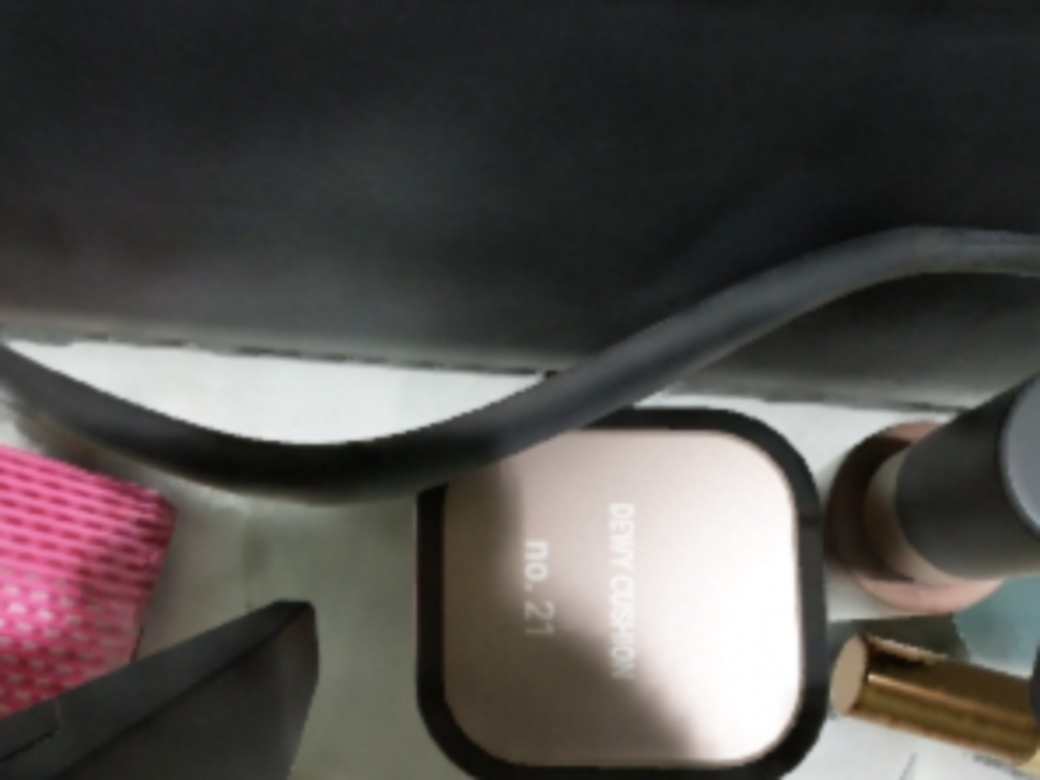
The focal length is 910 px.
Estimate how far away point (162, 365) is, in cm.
24.3
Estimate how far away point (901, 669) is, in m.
0.205
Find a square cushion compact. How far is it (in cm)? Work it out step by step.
Position in the image: (653, 669)
Edges: (414, 601), (826, 601)
Size in pixels = 826 - 414 = 412 px
Physical size ~ 6.2 cm
Depth = focal length * physical size / size in pixels = 910 * 6.2 / 412 = 13.7 cm
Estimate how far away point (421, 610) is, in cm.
13.7
